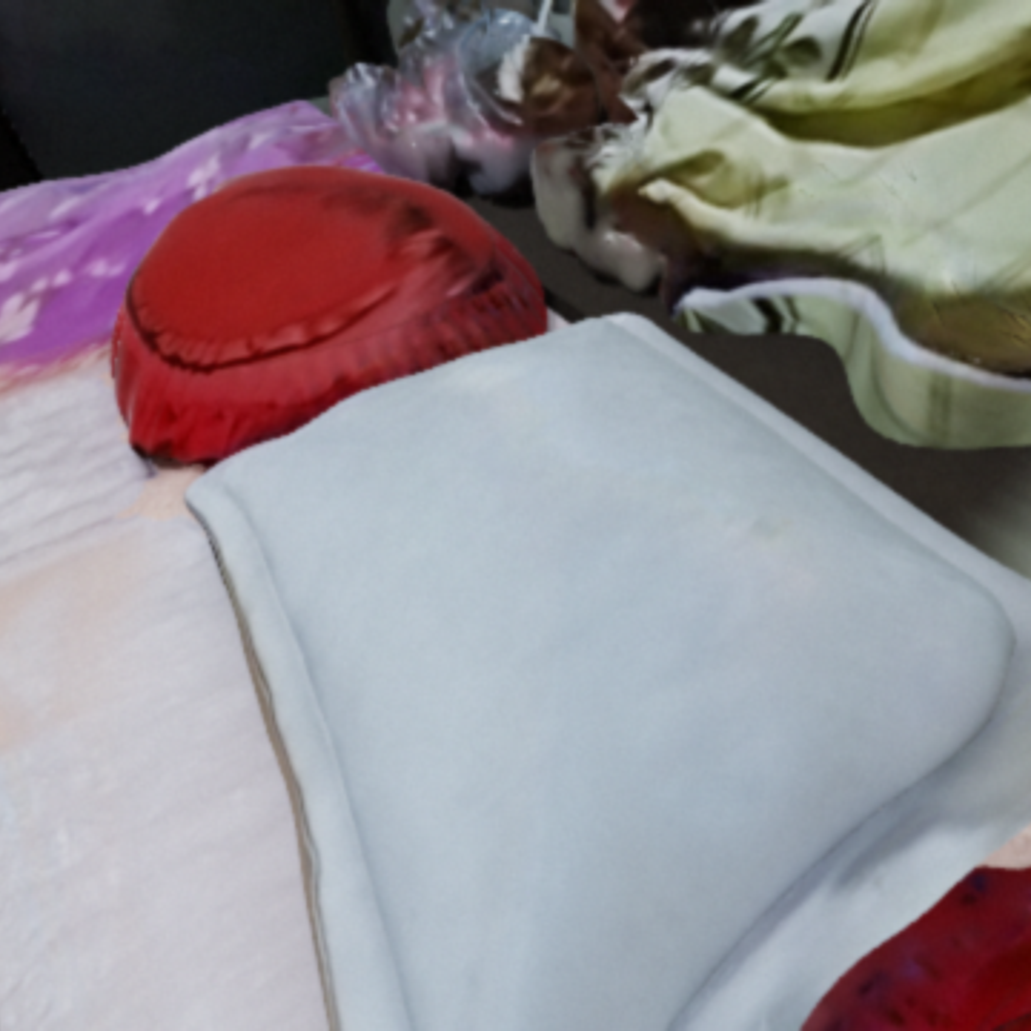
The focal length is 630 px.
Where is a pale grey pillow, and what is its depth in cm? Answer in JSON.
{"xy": [651, 579], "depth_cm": 26.3}
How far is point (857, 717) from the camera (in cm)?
24.9
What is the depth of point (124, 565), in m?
0.384
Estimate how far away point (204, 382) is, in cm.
42.9
